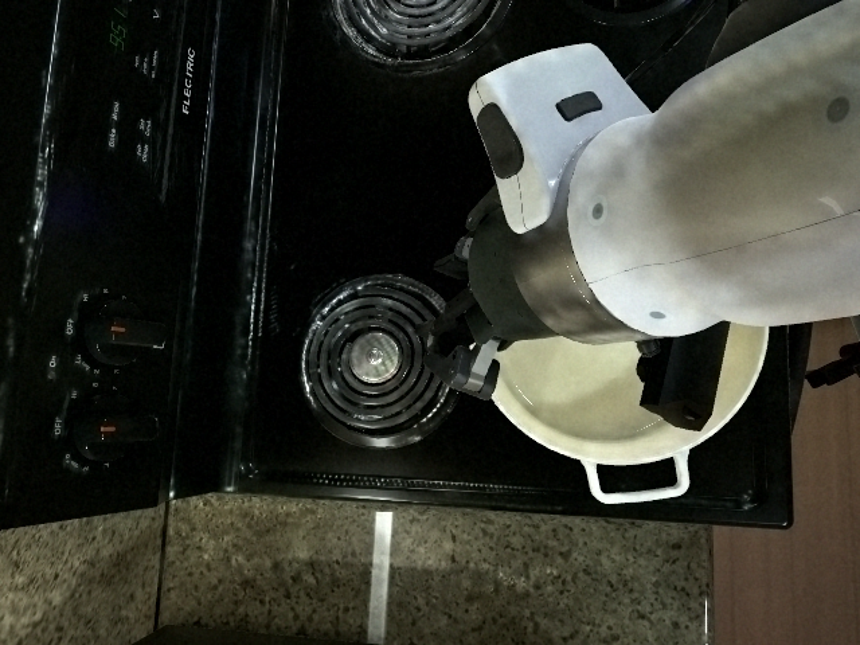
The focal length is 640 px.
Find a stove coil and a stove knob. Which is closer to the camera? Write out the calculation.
Stove coil: pixel (366, 355), depth: about 67.9 cm
Stove knob: pixel (110, 332), depth: about 46.6 cm
Comparison: 46.6 < 67.9
Answer: stove knob
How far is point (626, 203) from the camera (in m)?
0.214
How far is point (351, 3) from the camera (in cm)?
74.4
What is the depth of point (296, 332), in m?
0.711
